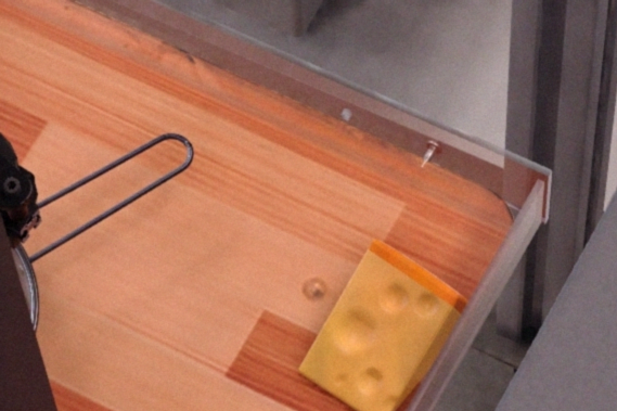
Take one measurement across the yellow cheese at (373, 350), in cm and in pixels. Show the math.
Actual span: about 5.7 cm
Opposite edges: (344, 402), (422, 267)
Span in the image = sqrt((422 - 344)^2 + (402 - 267)^2) = 156 px
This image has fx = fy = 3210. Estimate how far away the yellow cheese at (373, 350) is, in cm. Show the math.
Depth = focal length * actual span / span in the image = 3210 * 5.7 / 156 = 117.3 cm
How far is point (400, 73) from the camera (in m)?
1.64
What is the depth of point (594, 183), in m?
1.55
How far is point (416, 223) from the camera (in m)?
1.19
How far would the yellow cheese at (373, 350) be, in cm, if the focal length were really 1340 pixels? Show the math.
Depth = focal length * actual span / span in the image = 1340 * 5.7 / 156 = 49.0 cm
